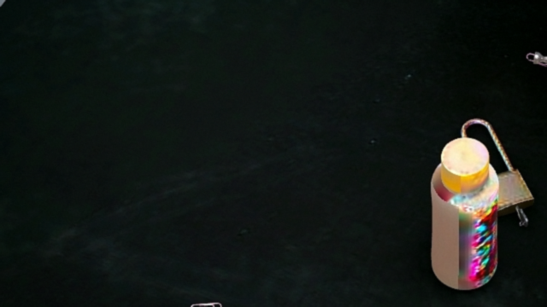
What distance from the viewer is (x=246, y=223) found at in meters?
1.55

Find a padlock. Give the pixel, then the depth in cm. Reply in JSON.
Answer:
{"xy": [520, 199], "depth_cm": 153.0}

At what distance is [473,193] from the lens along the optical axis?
4.558ft

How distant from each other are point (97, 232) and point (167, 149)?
11.0cm

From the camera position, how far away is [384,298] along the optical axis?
1494mm

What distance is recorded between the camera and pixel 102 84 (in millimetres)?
1661

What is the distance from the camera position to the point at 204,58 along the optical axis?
167.1 centimetres

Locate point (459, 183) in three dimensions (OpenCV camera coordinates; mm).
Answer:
(150, 24, 1377)

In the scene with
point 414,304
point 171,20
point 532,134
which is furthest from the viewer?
point 171,20

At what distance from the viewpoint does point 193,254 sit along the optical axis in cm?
153.6

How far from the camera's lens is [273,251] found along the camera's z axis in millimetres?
1532

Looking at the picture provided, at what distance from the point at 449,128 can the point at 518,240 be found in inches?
5.46

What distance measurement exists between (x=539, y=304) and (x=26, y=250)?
46.2cm

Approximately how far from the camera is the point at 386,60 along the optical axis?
165.3cm

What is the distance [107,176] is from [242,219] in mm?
139

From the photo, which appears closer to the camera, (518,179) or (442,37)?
(518,179)

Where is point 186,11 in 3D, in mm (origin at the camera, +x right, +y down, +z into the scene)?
(-87, -142, 1709)
